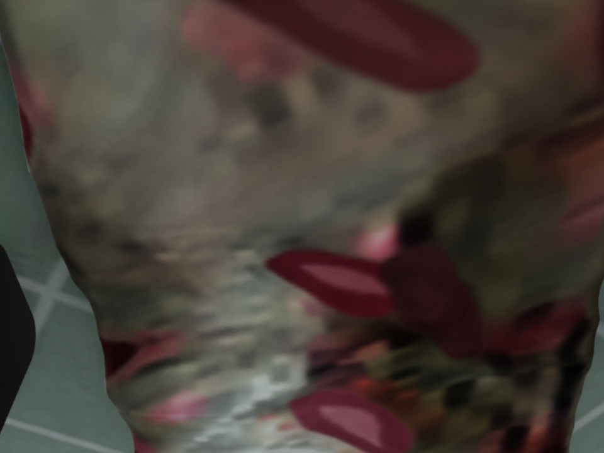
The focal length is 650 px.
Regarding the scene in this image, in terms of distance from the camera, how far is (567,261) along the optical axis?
0.080 m

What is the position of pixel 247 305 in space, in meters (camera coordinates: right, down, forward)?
(-0.007, 0.010, 0.086)

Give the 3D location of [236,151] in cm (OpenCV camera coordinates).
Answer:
(-0.7, -0.8, 6.9)

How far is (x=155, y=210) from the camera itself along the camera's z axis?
7.4cm

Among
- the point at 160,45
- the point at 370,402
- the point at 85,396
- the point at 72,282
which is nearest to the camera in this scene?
the point at 160,45

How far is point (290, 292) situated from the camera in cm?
8.3

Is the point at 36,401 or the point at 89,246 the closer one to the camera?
the point at 89,246

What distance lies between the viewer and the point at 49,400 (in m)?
0.149

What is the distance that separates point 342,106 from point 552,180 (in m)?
0.025

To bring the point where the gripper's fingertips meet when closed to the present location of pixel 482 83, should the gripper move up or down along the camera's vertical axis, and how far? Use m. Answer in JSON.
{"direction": "up", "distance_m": 0.019}

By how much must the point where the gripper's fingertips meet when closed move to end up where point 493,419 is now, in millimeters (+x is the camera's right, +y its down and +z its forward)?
(27, 25, 4)

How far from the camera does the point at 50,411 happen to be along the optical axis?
0.152 m

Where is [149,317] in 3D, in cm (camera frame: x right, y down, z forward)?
(-2.1, 1.2, 8.8)

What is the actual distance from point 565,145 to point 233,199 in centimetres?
3.6

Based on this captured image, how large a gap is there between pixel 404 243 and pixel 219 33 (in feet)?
0.106

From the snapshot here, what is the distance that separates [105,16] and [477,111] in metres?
0.037

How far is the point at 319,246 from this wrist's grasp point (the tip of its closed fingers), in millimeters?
21

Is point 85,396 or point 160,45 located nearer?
point 160,45

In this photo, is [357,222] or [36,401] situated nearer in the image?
[357,222]

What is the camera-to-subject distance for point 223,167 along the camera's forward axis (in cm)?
7.0

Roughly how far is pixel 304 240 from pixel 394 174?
0.043 ft

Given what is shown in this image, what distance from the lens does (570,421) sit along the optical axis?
99 mm

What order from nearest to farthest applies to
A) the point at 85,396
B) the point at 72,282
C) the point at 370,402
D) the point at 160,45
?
1. the point at 160,45
2. the point at 370,402
3. the point at 72,282
4. the point at 85,396

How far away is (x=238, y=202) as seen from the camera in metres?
0.073

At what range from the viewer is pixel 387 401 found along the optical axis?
0.317 feet

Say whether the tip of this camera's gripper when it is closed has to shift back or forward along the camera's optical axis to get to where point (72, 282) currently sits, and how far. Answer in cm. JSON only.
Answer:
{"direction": "forward", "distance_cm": 2.8}
